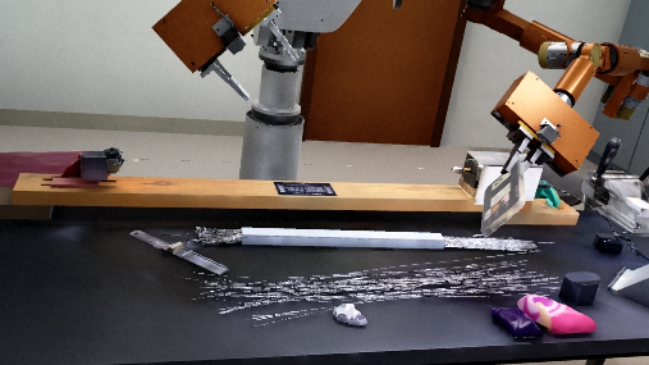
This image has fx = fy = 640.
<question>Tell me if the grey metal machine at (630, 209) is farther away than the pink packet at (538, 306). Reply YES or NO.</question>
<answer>YES.</answer>
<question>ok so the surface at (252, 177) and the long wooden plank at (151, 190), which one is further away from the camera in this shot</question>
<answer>The surface at (252, 177).</answer>
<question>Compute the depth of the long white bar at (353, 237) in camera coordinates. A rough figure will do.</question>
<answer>1.00 m.</answer>
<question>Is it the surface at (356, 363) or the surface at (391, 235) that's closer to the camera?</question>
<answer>The surface at (356, 363).</answer>
